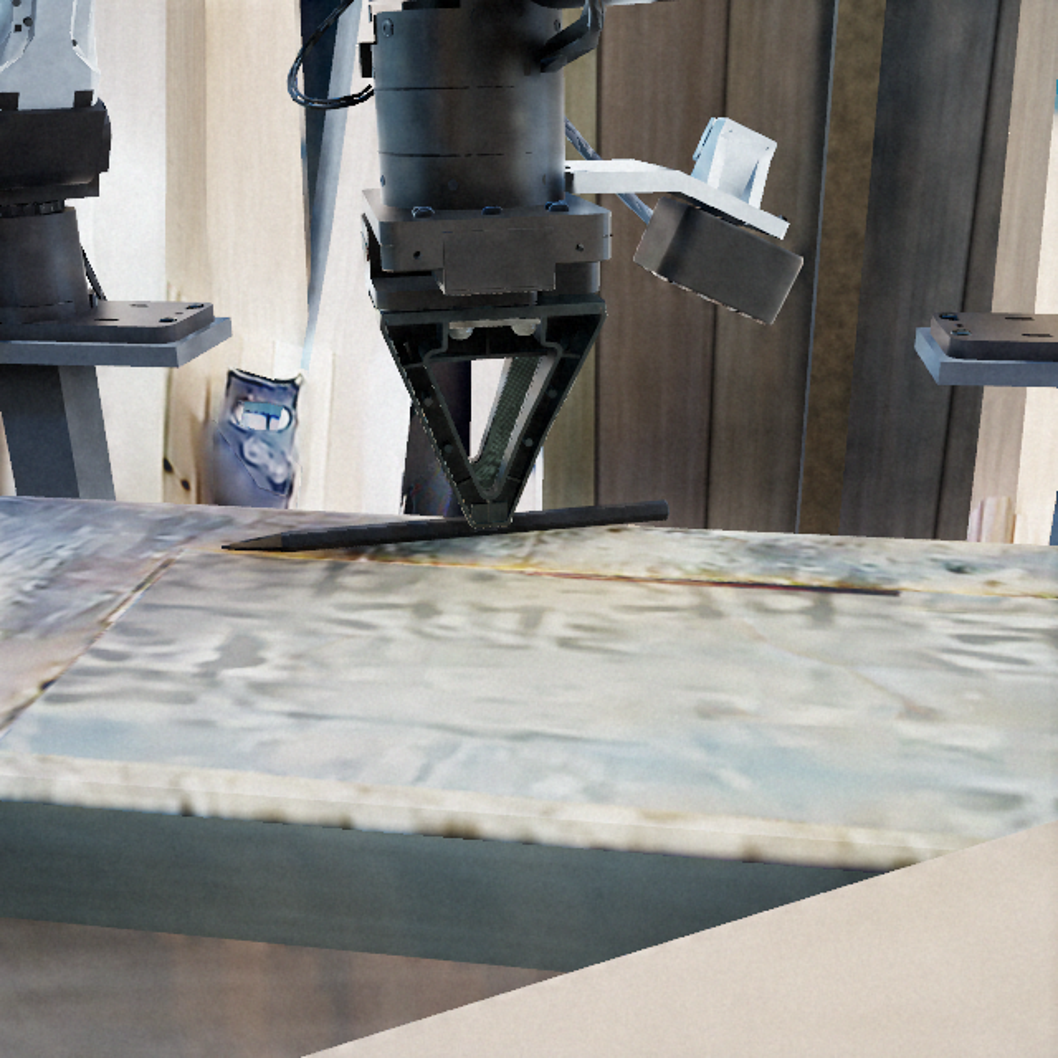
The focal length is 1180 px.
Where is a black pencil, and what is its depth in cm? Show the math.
Location: (425, 531)
Endpoints: (221, 547), (669, 510)
Apparent span = sqrt((669 - 221)^2 + (547 - 510)^2) = 450 px
Real span ≈ 15.6 cm
Distance from the camera = focal length * real span / apparent span = 1180 * 15.6 / 450 = 40.9 cm
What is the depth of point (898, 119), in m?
1.92
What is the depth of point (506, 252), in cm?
32.4
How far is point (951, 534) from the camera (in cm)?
217.0
